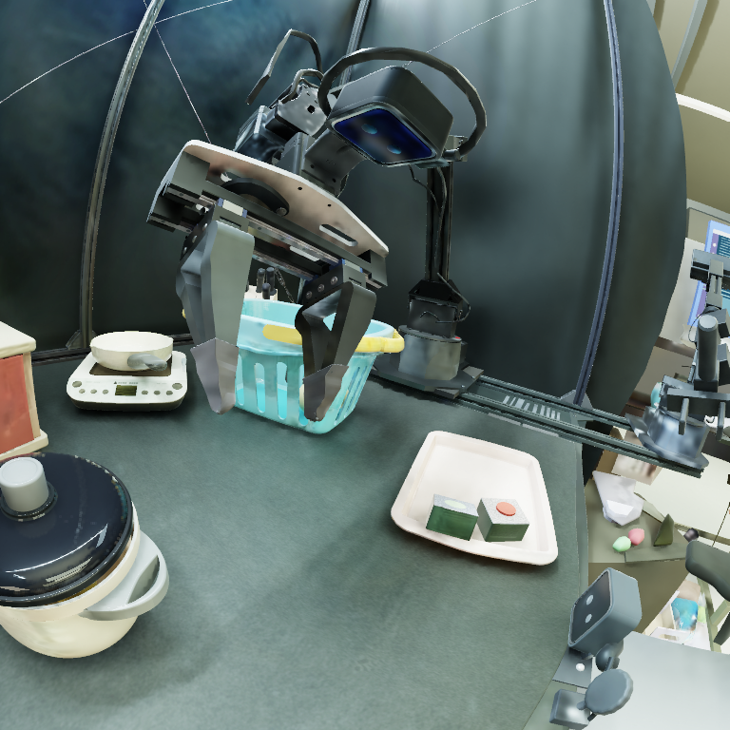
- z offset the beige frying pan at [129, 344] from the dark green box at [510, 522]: 203 mm.
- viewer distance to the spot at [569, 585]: 213 mm.
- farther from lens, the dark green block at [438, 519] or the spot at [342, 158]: The dark green block at [438, 519].
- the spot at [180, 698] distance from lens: 102 mm.
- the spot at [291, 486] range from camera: 306 mm.
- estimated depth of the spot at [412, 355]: 641 mm.
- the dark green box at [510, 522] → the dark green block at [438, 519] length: 65 mm.
